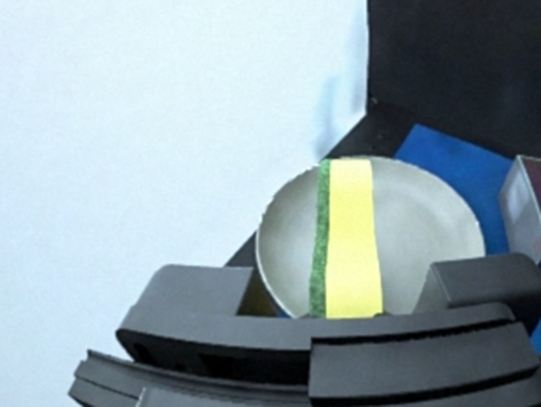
I want to know how far pixel (383,271) is from the camera.

254 millimeters

For pixel (224,388) and pixel (316,282), whose distance to the camera is larger?

pixel (316,282)

how far away is pixel (96,378) from pixel (339,201)

138 millimeters

